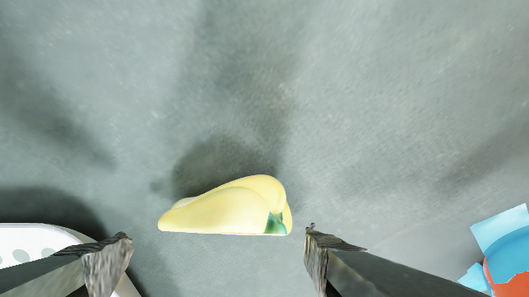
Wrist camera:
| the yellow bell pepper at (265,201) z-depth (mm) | 116 |
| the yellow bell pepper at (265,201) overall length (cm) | 5.4 |
